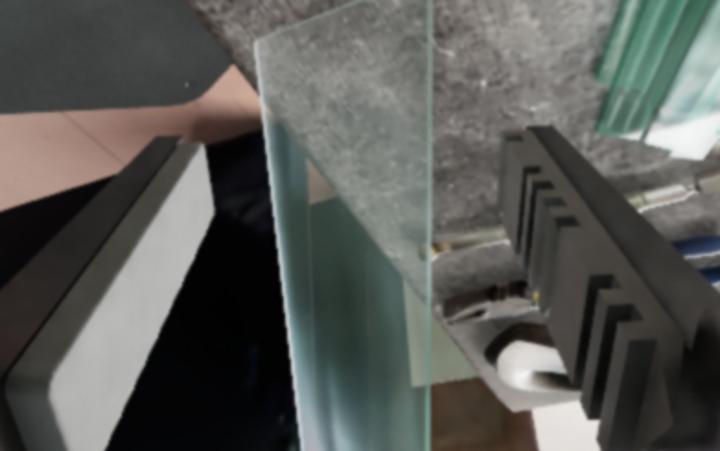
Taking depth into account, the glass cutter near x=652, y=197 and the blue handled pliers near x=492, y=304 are 13 cm apart.
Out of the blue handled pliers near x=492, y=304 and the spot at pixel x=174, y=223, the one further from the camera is the blue handled pliers near x=492, y=304.
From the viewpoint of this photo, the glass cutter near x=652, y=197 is 32 cm away.
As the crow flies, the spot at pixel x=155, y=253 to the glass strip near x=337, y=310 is 5 cm.
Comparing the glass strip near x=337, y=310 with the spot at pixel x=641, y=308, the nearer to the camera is the spot at pixel x=641, y=308.
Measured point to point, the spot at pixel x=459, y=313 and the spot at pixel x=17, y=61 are 58 cm apart.
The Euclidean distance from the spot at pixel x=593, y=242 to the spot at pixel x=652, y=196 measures 30 cm.
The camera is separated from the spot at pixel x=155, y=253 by 6 cm.
